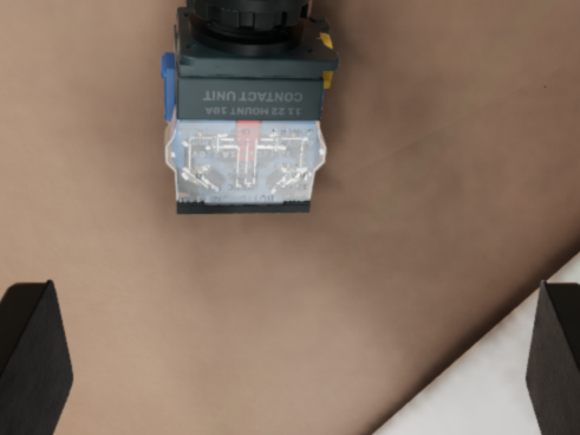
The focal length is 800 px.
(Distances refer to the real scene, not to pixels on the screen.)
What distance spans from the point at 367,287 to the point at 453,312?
0.03 m

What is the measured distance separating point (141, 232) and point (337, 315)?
0.224 feet

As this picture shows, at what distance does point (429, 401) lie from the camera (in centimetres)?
25.6

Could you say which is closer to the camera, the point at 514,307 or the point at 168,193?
the point at 168,193

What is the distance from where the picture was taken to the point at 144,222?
0.741 ft

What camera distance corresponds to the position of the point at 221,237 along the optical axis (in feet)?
0.76

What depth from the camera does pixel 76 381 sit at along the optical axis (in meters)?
0.25

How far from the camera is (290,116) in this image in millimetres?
179

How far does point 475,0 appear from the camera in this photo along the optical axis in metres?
0.20

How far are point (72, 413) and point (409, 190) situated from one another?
12.8cm

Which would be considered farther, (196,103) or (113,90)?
(113,90)

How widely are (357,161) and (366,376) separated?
0.270 ft

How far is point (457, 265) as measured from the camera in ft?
0.82

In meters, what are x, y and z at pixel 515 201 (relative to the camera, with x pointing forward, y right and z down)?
(0.241, 0.069, -0.005)

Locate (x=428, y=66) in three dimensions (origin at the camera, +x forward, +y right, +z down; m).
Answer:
(0.213, 0.037, -0.040)

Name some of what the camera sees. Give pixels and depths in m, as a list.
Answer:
- red push button (229, 125): 0.179 m

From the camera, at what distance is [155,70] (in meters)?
0.20
